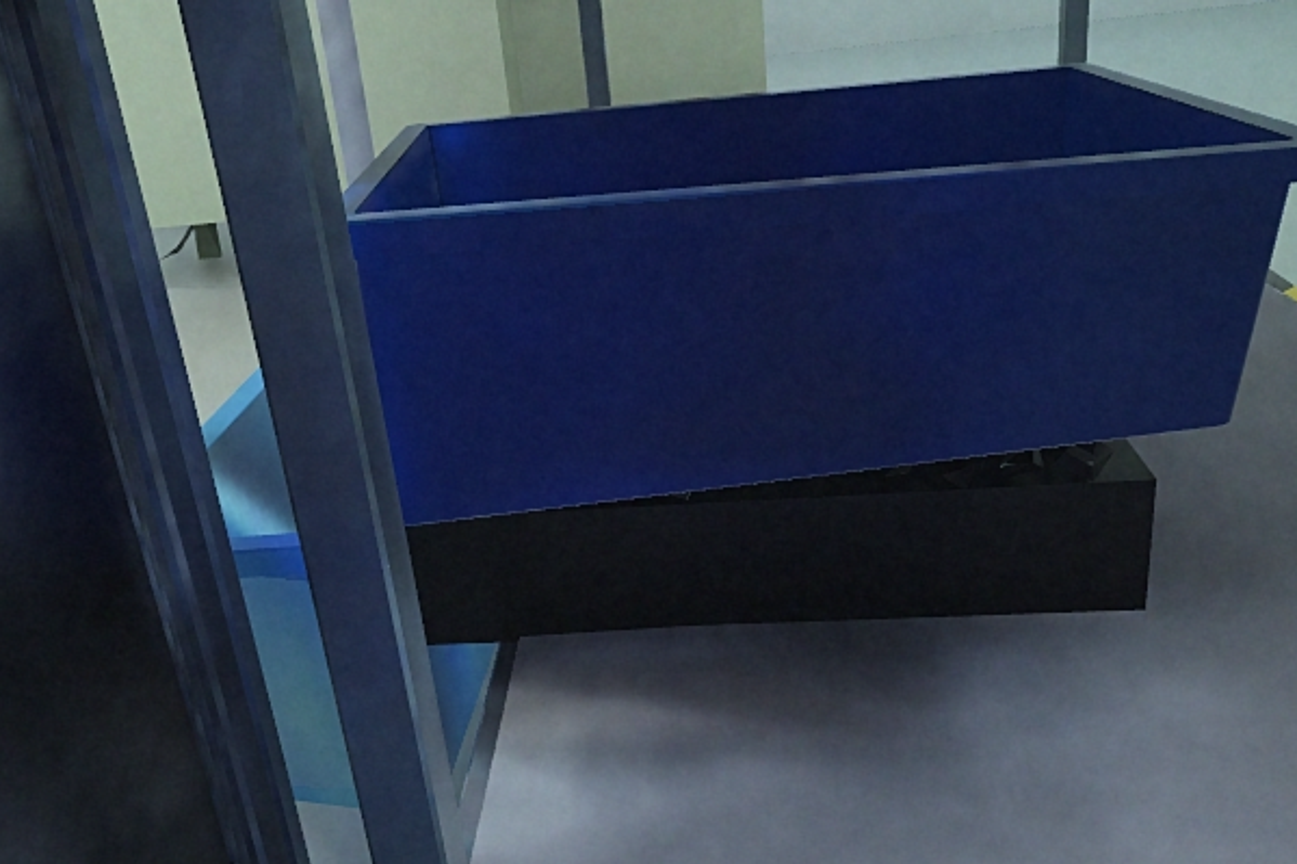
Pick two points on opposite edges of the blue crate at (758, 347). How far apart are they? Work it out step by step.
Real size: about 31.9 cm
Edge pixels: (840, 84), (867, 619)
Size in pixels = sqrt((867 - 840)^2 + (619 - 84)^2) = 536 px
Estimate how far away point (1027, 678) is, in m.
0.62
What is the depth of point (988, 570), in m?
0.66
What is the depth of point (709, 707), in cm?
62.6
